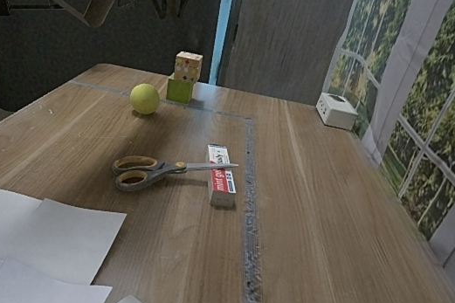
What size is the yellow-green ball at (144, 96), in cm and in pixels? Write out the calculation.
True span ≈ 6.2 cm
Opposite edges: (144, 84), (144, 114)
Span in pixels = 114 − 84 = 30 px
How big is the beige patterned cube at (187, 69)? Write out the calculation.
True span ≈ 6.6 cm
Opposite edges: (185, 81), (190, 53)
Span in pixels = √((190 − 185)² + (81 − 53)²) = 28 px
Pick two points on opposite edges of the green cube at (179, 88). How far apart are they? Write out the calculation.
True span ≈ 6.5 cm
Opposite edges: (167, 86), (192, 91)
Span in pixels = √((192 − 167)² + (91 − 86)²) = 25 px
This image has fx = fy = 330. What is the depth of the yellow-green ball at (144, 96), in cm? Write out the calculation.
Distance from the camera = focal length × true span / span in pixels = 330 × 6.2 / 30 = 68.2 cm
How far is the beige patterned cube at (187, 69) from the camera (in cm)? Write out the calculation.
Distance from the camera = focal length × true span / span in pixels = 330 × 6.6 / 28 = 77.8 cm
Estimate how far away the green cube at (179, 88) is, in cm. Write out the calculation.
Distance from the camera = focal length × true span / span in pixels = 330 × 6.5 / 25 = 85.8 cm
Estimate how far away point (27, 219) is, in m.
0.41
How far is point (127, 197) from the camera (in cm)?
47.9
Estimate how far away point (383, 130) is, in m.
0.68
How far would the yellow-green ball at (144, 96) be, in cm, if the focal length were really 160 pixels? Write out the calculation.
Distance from the camera = focal length × true span / span in pixels = 160 × 6.2 / 30 = 33.1 cm
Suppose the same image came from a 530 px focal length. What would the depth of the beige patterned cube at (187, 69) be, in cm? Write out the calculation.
Distance from the camera = focal length × true span / span in pixels = 530 × 6.6 / 28 = 124.9 cm
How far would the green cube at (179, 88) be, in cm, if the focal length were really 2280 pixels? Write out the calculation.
Distance from the camera = focal length × true span / span in pixels = 2280 × 6.5 / 25 = 592.8 cm
